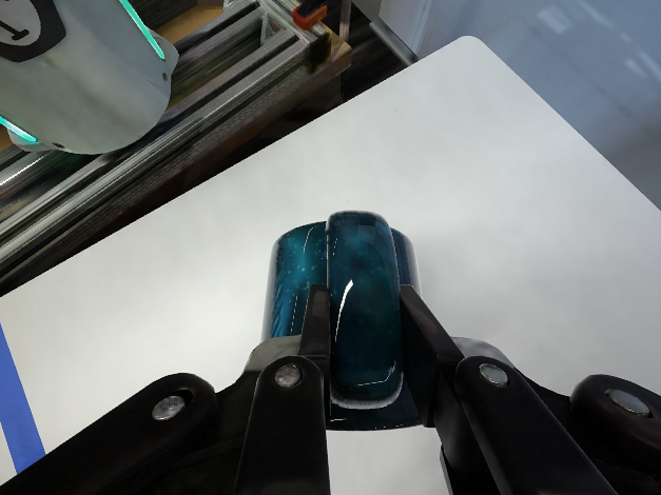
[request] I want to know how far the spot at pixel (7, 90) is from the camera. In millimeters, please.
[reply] Approx. 189 millimetres.
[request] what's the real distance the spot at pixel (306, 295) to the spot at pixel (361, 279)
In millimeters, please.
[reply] Approx. 45 millimetres.
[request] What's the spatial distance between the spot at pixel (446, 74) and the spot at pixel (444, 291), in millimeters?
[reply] Approx. 265 millimetres.
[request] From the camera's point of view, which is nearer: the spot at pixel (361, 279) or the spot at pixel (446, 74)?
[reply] The spot at pixel (361, 279).
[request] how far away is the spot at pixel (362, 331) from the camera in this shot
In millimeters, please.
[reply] Approx. 75 millimetres.
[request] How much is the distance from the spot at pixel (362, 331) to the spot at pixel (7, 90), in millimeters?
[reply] Approx. 318 millimetres.
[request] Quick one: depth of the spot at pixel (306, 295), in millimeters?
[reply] Approx. 117 millimetres.
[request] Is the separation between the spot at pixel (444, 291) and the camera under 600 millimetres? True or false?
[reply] True.
